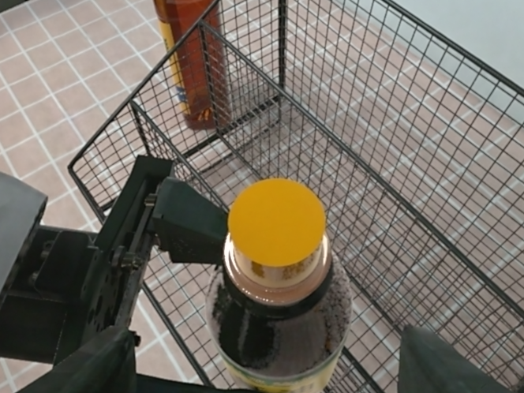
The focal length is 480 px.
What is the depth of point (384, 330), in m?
0.430
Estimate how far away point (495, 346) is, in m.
0.421
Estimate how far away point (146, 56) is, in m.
0.628
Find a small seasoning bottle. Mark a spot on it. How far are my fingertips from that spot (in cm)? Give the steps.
Where the fingertips would meet: at (268, 362), depth ≈ 11.0 cm
Small seasoning bottle: at (302, 323), depth ≈ 14.3 cm
Forward = object depth - fingertip depth = 14.3 - 11.0 = 3.3 cm
Right of the fingertips ≈ 1.0 cm
Down from the fingertips ≈ 0.3 cm
Distance = √(forward² + right² + down²) = √(3.3² + 1.0² + 0.3²) = 3.5 cm
